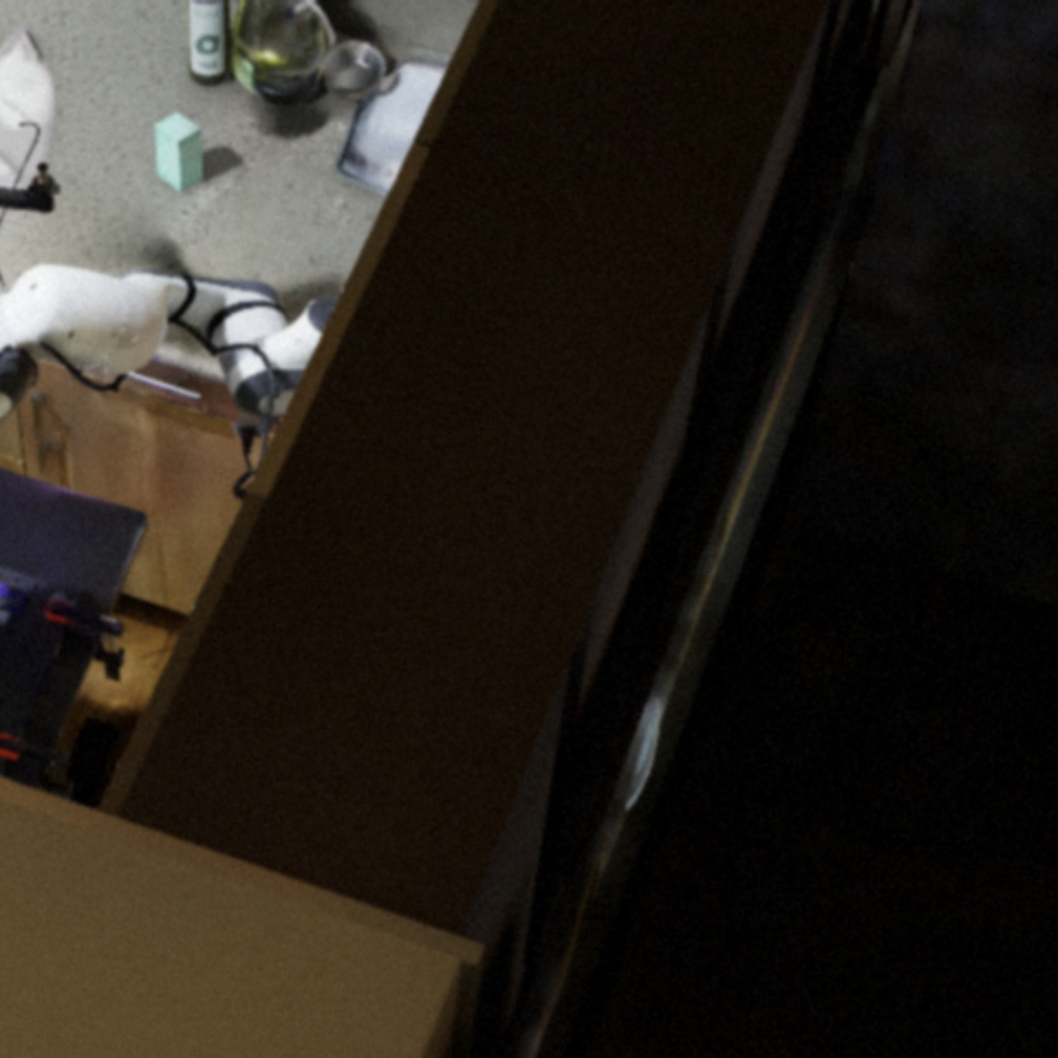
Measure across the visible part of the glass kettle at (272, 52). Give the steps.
Physical size: about 13.4 cm
Edge pixels: (231, 52), (324, 52)
Size in pixels = 324 - 231 = 93 px
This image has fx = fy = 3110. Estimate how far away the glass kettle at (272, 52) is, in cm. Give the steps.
Depth = focal length * physical size / size in pixels = 3110 * 13.4 / 93 = 448.1 cm
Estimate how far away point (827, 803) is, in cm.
495.7
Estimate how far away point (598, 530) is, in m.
2.569
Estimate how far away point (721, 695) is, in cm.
505.5
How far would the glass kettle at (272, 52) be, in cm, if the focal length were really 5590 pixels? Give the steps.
Depth = focal length * physical size / size in pixels = 5590 * 13.4 / 93 = 805.4 cm
